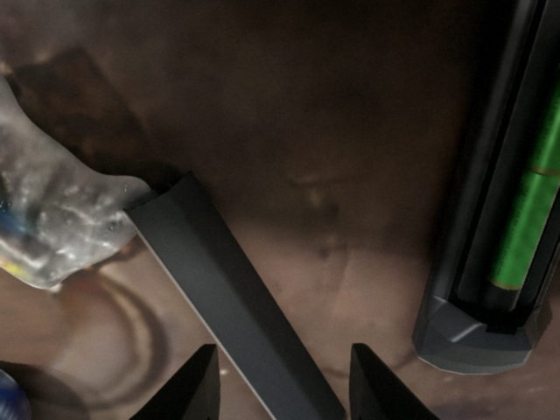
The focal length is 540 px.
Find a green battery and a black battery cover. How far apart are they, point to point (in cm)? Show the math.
Green battery: at (504, 269), depth ≈ 20.8 cm
Black battery cover: at (221, 270), depth ≈ 22.3 cm
Difference across the image ≈ 11.1 cm
Depth difference = 22.3 - 20.8 = 1.5 cm
Straight-line distance = √(difference across the image² + depth difference²) = √(11.1² + 1.5²) = 11.2 cm
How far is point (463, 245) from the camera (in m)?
0.214
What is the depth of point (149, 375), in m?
0.266
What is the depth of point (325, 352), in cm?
25.8
